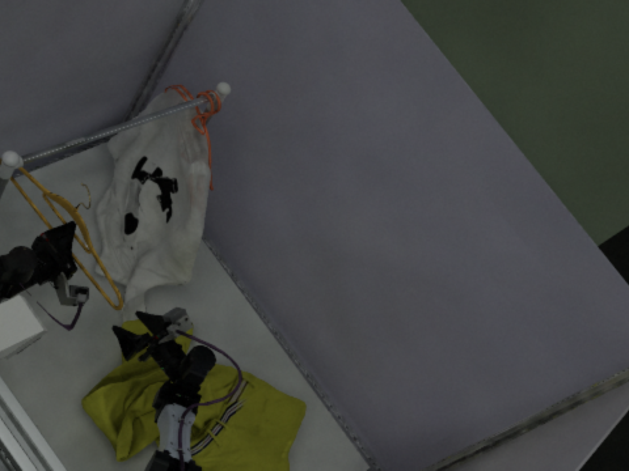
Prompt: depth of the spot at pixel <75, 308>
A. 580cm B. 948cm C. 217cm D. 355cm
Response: C. 217cm

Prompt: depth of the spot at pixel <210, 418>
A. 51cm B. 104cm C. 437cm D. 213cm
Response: D. 213cm

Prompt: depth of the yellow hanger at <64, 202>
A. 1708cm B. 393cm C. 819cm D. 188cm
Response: D. 188cm

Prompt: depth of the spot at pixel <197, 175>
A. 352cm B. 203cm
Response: B. 203cm

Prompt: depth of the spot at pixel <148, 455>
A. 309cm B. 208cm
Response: B. 208cm

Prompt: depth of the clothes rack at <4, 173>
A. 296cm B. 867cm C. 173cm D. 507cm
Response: C. 173cm

